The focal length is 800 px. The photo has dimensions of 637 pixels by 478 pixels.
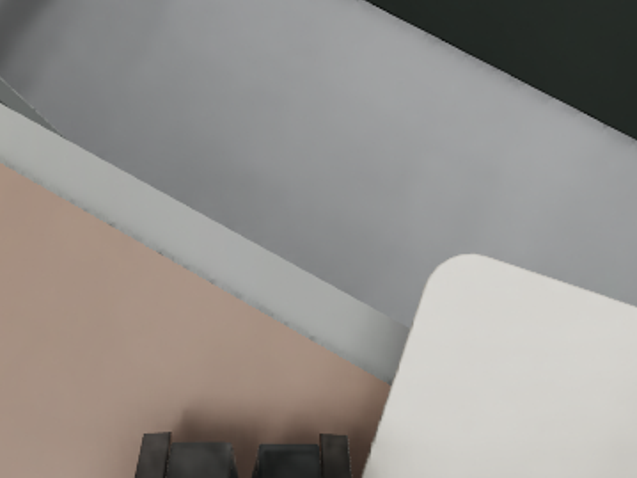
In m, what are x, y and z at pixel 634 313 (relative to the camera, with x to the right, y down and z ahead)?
(0.059, 0.014, 0.152)

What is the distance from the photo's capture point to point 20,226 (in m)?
0.16

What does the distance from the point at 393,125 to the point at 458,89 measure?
0.09 meters

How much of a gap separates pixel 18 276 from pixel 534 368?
101 mm

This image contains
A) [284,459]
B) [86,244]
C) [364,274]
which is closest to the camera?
[284,459]

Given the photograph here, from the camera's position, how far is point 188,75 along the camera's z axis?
0.94 meters

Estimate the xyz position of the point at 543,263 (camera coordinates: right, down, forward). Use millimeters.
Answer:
(253, 28, 913)

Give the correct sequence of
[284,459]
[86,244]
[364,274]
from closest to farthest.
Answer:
[284,459] < [86,244] < [364,274]

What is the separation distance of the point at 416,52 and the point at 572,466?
33.27 inches

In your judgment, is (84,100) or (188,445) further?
(84,100)

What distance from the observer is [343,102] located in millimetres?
940

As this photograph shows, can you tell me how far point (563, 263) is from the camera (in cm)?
91.3

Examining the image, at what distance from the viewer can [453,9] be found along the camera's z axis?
0.95m

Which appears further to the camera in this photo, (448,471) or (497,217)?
(497,217)

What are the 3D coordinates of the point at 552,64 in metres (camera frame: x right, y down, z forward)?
(0.266, -0.198, 0.939)

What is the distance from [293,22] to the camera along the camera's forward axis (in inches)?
37.55

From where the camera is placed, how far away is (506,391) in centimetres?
14.9

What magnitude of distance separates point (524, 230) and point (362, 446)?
0.80 meters

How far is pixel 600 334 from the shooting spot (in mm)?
151

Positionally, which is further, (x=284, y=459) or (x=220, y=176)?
(x=220, y=176)

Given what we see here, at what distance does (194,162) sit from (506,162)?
35.8cm

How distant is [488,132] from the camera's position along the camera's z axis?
936mm

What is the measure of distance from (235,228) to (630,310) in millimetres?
780
